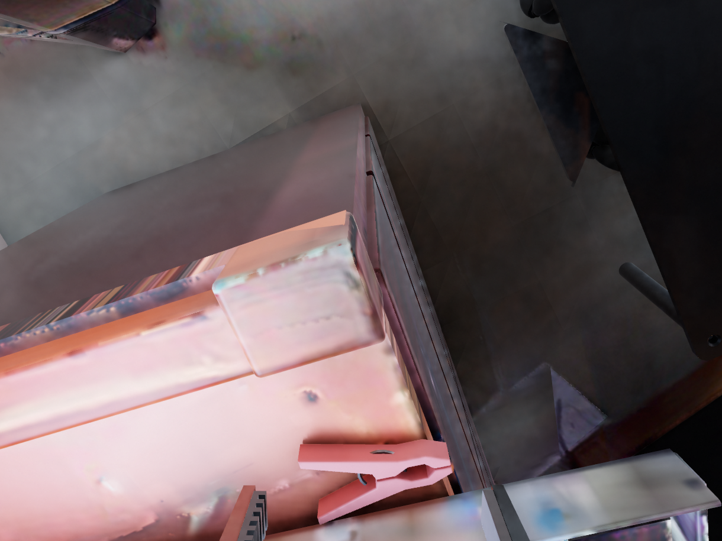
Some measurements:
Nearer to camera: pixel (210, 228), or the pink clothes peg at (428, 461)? pink clothes peg at (428, 461)
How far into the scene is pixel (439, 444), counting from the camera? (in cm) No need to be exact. 21
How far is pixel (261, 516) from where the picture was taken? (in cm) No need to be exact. 16
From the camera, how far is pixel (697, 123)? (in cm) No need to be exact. 45
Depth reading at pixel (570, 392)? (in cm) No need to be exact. 93
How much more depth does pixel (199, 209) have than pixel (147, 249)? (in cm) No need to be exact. 7
